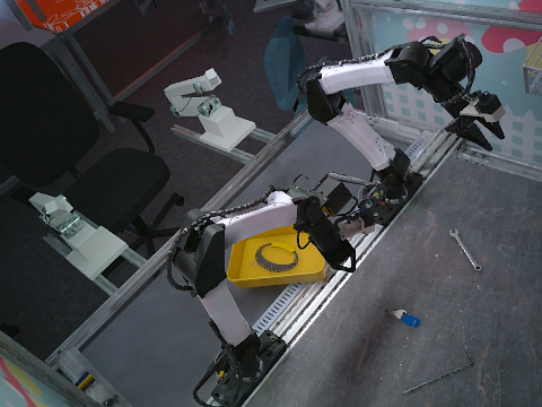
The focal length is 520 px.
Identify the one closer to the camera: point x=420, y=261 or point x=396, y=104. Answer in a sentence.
Of point x=420, y=261 and point x=396, y=104, the one in front from the camera's view is point x=420, y=261.
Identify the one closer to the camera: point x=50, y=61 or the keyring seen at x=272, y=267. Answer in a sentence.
Of point x=50, y=61 and the keyring seen at x=272, y=267, the one in front from the camera's view is the keyring seen at x=272, y=267.
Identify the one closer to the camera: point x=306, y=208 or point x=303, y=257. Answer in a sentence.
Of point x=306, y=208 and point x=303, y=257, the one in front from the camera's view is point x=306, y=208.
